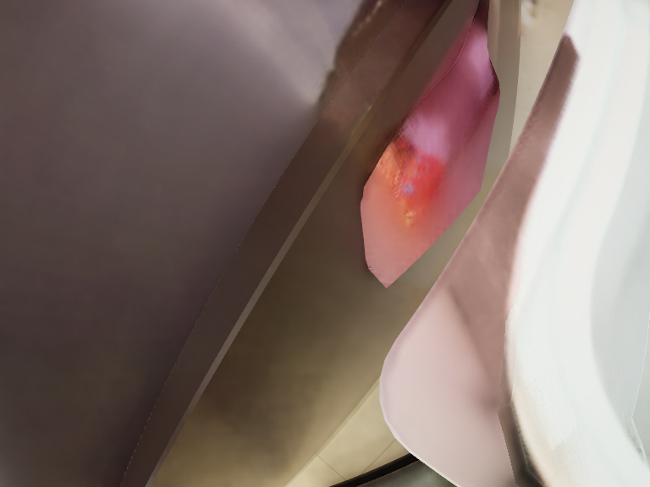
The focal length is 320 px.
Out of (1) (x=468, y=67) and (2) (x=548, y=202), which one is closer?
(2) (x=548, y=202)

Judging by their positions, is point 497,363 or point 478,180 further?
point 478,180

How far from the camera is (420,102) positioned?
0.214 metres

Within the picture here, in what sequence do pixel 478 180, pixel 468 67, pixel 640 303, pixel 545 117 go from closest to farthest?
1. pixel 640 303
2. pixel 545 117
3. pixel 468 67
4. pixel 478 180

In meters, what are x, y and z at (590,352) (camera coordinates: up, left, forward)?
(-0.035, -0.087, 0.076)

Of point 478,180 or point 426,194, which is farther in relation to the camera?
point 478,180

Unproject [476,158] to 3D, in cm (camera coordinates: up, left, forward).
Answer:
(7.8, -14.0, 26.7)

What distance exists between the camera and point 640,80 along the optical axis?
76 mm

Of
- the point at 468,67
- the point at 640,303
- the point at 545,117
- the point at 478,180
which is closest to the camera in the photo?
the point at 640,303

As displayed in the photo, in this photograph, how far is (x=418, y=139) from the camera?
219 millimetres

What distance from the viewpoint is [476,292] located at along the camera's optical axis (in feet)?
0.307

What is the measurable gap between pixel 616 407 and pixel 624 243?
2.22 inches

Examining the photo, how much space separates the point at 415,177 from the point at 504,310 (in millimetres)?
161

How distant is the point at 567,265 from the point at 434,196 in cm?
18.0

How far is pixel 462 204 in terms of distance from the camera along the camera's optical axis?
0.280 m

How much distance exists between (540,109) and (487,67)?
192 mm

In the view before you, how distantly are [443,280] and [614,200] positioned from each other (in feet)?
0.234

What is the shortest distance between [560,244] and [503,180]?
0.030m

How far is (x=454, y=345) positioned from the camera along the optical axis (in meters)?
0.093

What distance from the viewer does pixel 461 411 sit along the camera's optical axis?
0.087m

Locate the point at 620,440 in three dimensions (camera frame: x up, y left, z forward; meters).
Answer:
(-0.068, -0.101, 0.061)

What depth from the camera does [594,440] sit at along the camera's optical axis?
6.6 cm

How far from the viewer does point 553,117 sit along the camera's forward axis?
0.090 m
